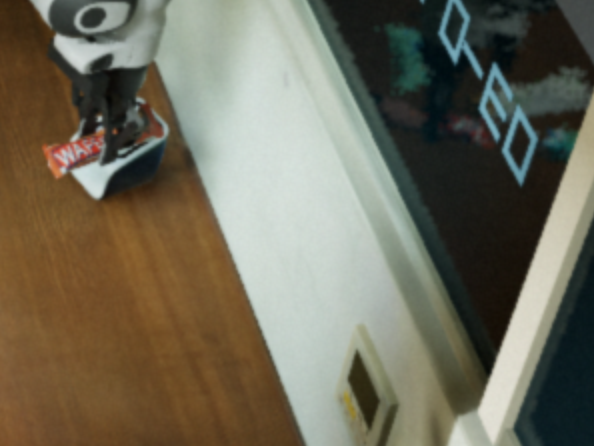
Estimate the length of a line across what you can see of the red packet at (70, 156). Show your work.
True size ≈ 6.9 cm
Endpoints: (48, 162), (99, 149)
Size in pixels = √((99 - 48)² + (162 - 149)²) = 53 px
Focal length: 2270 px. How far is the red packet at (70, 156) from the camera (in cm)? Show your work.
Depth = focal length × true size / size in pixels = 2270 × 6.9 / 53 = 295.5 cm
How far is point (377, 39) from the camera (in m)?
2.541
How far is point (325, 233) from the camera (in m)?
2.636
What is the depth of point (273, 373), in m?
2.829
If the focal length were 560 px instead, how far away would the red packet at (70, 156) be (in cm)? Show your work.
Depth = focal length × true size / size in pixels = 560 × 6.9 / 53 = 72.9 cm
